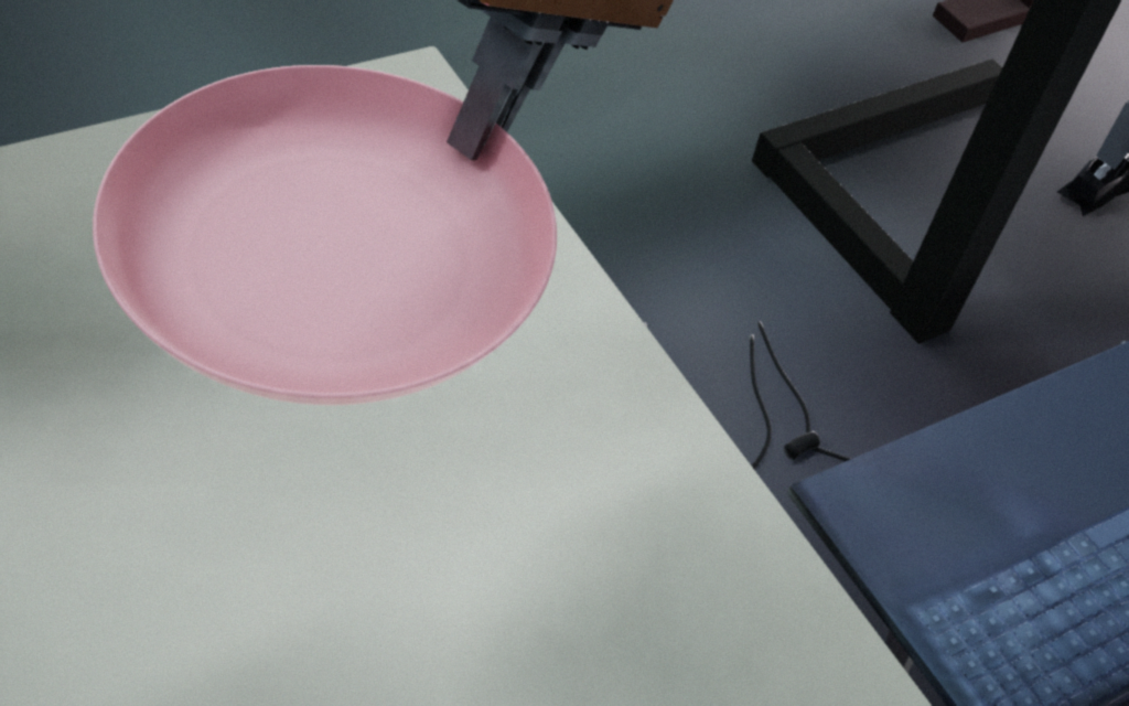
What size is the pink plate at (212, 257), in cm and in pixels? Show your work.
Actual span ≈ 19.4 cm
Opposite edges: (92, 235), (556, 235)
Span in the image = 556 - 92 = 464 px
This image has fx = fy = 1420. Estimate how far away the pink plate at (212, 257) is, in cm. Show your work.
Distance from the camera = focal length × actual span / span in the image = 1420 × 19.4 / 464 = 59.4 cm
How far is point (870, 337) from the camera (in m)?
1.958
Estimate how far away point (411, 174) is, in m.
0.656
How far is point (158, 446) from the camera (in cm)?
78.9
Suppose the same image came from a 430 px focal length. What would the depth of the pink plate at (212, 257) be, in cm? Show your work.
Distance from the camera = focal length × actual span / span in the image = 430 × 19.4 / 464 = 18.0 cm
